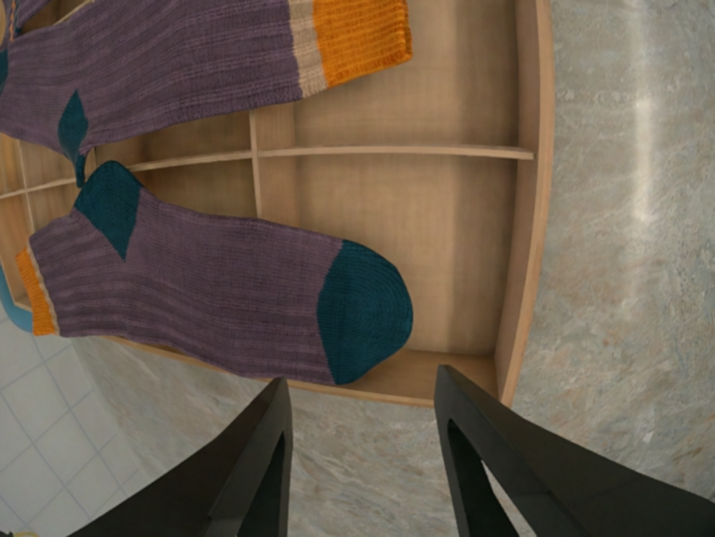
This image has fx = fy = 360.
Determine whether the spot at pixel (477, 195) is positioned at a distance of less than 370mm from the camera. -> Yep.
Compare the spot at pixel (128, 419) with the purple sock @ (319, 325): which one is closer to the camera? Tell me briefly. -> The purple sock @ (319, 325) is the nearer one.
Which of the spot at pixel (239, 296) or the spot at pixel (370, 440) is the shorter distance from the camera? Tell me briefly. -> It looks like the spot at pixel (239, 296) is nearer.
